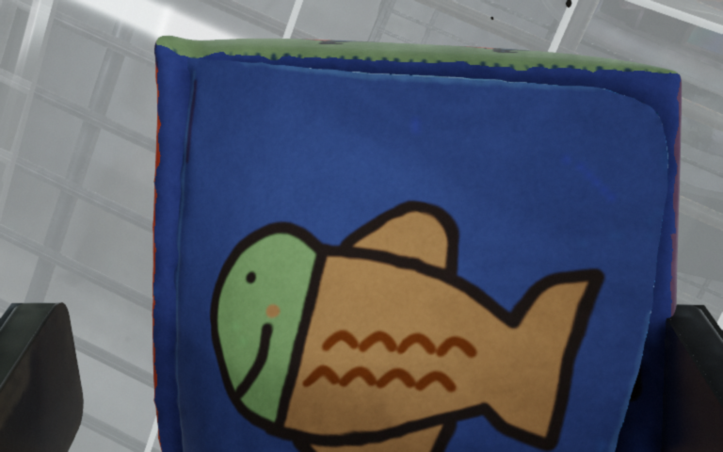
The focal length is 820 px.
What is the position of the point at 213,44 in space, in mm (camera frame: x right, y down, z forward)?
(-22, -27, 123)

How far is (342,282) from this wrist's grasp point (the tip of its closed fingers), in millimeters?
25

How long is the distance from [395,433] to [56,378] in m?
0.049

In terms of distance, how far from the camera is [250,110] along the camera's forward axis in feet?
0.375

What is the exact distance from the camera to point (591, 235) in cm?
10.7

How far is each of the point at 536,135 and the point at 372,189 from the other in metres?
0.023

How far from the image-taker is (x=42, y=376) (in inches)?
4.41

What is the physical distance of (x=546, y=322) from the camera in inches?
4.31

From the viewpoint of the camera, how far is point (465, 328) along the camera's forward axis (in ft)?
0.367

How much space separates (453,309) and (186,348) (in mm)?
40

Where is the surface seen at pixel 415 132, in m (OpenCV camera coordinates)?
(0.007, -0.012, 0.110)

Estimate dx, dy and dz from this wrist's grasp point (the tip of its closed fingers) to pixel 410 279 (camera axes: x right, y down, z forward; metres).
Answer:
(0.007, -0.007, -0.025)

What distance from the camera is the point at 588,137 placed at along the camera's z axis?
0.344 ft

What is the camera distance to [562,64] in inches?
4.46

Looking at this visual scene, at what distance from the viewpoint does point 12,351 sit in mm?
107

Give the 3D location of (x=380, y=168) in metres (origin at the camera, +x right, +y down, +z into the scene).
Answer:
(0.003, -0.008, 0.111)

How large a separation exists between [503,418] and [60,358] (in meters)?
0.063

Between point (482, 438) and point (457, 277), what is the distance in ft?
0.070

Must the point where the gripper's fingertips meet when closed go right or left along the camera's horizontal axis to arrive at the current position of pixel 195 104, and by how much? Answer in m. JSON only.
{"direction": "left", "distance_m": 0.024}

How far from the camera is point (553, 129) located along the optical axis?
0.347ft

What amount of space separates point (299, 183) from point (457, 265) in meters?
0.024
